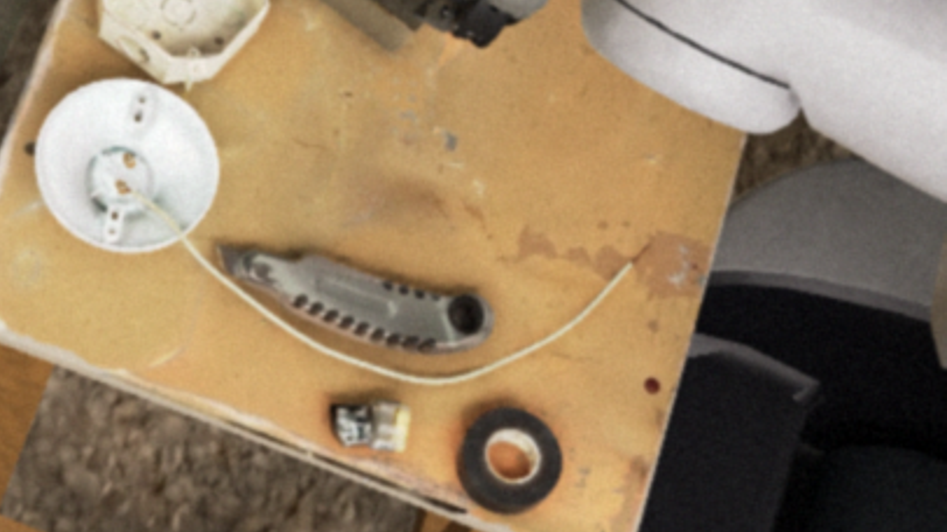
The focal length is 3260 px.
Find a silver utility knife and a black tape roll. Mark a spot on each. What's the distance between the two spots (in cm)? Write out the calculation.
Silver utility knife: at (327, 281), depth ≈ 187.7 cm
Black tape roll: at (488, 488), depth ≈ 183.9 cm
Gap across the image ≈ 14.6 cm
Depth gap = 187.7 - 183.9 = 3.8 cm
Distance = √(gap across the image² + depth gap²) = √(14.6² + 3.8²) = 15.1 cm
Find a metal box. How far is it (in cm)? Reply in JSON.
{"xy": [337, 1], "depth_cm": 195.4}
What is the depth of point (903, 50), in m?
1.298
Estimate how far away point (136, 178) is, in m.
1.872
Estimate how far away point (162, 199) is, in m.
1.876
